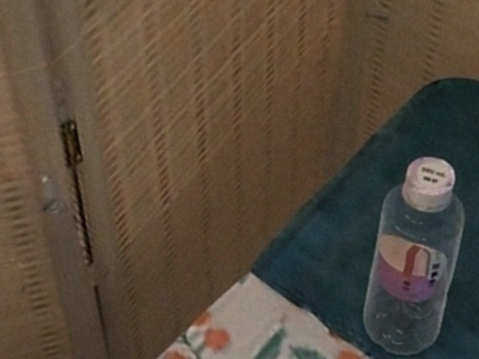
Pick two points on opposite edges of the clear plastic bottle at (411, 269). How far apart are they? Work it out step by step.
Physical span ≈ 5.4 cm
Edge pixels: (372, 263), (451, 277)
Span in pixels = √((451 − 372)² + (277 − 263)²) = 80 px
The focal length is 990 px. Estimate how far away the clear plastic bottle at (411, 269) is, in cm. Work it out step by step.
Distance from the camera = focal length × physical span ÷ span in pixels = 990 × 5.4 ÷ 80 = 66.8 cm
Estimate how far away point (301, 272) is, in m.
0.79
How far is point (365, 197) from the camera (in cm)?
84.2
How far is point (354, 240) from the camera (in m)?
0.81
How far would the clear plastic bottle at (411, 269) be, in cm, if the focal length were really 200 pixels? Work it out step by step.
Distance from the camera = focal length × physical span ÷ span in pixels = 200 × 5.4 ÷ 80 = 13.5 cm
